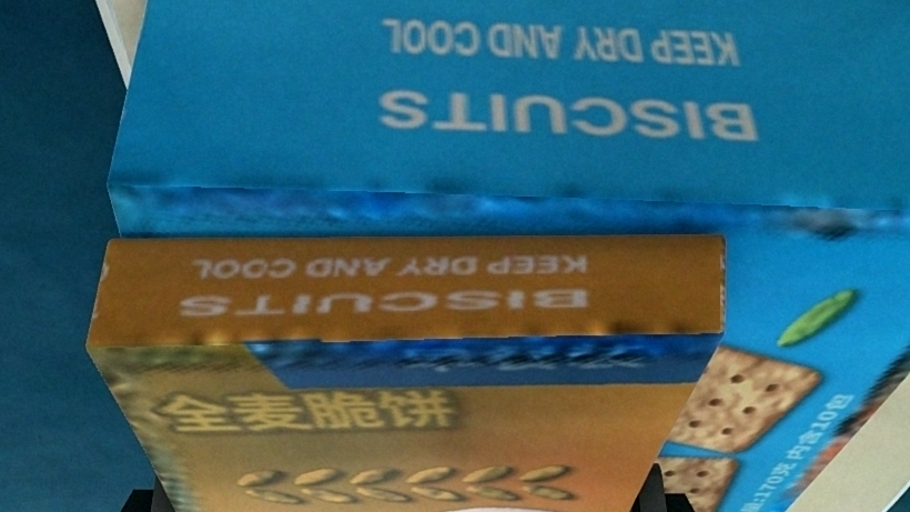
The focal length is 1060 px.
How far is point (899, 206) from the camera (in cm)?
15.3
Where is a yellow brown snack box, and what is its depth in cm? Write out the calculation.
Location: (567, 403)
Endpoints: (137, 439), (666, 439)
Size in pixels = 666 - 137 = 529 px
Physical size ~ 8.5 cm
Depth = focal length * physical size / size in pixels = 1060 * 8.5 / 529 = 17.0 cm
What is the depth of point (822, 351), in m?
0.18
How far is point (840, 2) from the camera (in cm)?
17.7
